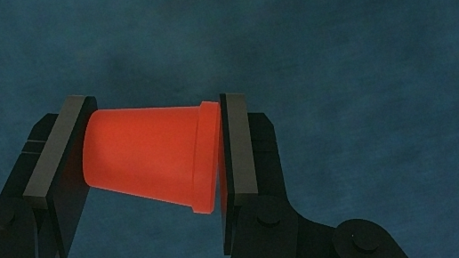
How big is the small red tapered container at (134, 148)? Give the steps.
Actual size: about 3.4 cm
Opposite edges: (82, 150), (217, 158)
Apparent size = sqrt((217 - 82)^2 + (158 - 150)^2) = 135 px
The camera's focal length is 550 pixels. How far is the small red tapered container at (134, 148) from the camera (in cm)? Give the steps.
Depth = focal length * actual size / apparent size = 550 * 3.4 / 135 = 13.9 cm
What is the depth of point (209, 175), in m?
0.131
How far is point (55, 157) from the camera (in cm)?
12.6
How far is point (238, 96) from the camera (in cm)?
14.4
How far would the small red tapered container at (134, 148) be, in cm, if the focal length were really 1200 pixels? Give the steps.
Depth = focal length * actual size / apparent size = 1200 * 3.4 / 135 = 30.2 cm
